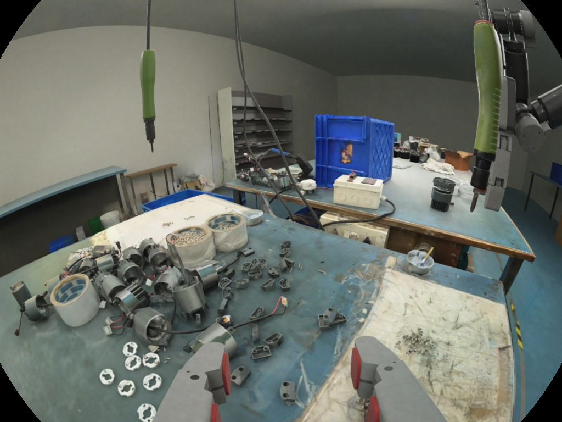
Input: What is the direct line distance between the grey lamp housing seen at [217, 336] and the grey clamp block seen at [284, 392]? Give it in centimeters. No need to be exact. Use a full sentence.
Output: The direct distance between the grey lamp housing seen at [217, 336] and the grey clamp block seen at [284, 392] works out to 10 centimetres.
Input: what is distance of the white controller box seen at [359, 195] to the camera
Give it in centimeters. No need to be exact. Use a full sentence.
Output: Measured from the camera, the white controller box seen at [359, 195] is 68 centimetres away.
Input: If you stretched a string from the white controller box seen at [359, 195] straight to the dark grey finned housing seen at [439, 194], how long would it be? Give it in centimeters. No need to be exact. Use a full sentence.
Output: Taking depth into account, the white controller box seen at [359, 195] and the dark grey finned housing seen at [439, 194] are 30 centimetres apart.
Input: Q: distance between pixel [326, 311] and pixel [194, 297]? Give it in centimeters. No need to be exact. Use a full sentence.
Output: distance from pixel [326, 311] to pixel [194, 297] is roughly 18 centimetres
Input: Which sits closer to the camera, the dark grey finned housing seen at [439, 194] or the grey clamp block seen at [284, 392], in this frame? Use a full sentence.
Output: Of the two, the dark grey finned housing seen at [439, 194] and the grey clamp block seen at [284, 392], the one nearest the camera is the grey clamp block.
